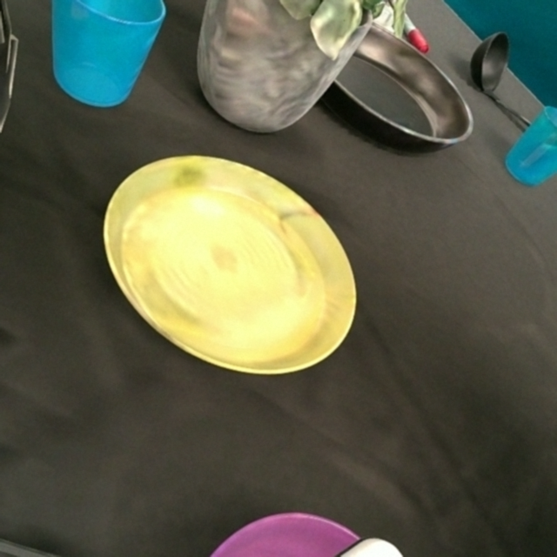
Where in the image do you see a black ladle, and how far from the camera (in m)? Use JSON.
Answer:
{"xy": [493, 57], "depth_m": 0.847}

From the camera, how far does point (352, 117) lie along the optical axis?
1.790 ft

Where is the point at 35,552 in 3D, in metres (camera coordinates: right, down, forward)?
(-0.097, 0.109, 0.204)

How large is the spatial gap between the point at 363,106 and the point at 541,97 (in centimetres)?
62.0

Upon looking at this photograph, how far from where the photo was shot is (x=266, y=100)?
0.433 metres

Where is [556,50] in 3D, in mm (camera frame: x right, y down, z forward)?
(494, -405, 915)

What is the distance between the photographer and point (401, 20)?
19.80 inches

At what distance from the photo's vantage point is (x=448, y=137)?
2.074 ft

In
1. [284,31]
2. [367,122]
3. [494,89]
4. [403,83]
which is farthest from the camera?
[494,89]

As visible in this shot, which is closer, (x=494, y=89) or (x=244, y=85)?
(x=244, y=85)

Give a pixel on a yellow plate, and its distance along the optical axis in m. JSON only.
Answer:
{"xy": [208, 294], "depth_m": 0.344}

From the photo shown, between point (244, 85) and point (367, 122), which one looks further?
point (367, 122)

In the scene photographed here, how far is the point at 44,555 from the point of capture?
0.204 m

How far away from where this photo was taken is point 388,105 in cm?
63.7

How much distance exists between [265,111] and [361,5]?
0.389 feet

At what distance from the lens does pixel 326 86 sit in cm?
45.1

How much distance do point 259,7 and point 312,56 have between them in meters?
0.053

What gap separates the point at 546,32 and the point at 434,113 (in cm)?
43.0

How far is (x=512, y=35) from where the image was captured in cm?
97.6
